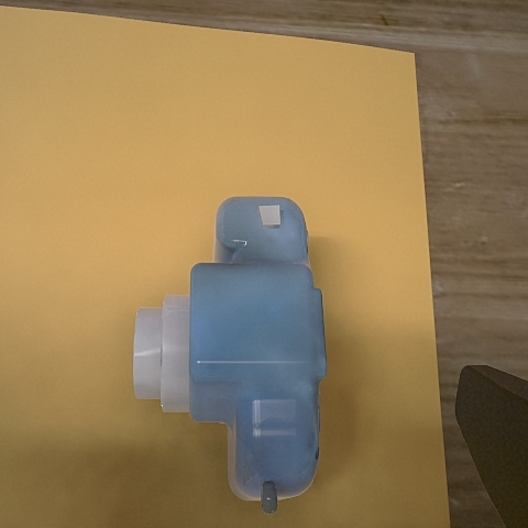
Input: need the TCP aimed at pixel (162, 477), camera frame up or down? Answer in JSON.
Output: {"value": "down"}
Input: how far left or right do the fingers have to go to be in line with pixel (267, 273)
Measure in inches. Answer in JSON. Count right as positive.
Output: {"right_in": 0.5}
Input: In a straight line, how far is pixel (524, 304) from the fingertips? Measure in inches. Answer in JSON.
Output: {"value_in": 6.2}
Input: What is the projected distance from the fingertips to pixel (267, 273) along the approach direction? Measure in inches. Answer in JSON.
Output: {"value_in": 1.9}
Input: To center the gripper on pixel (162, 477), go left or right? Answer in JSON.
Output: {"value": "left"}
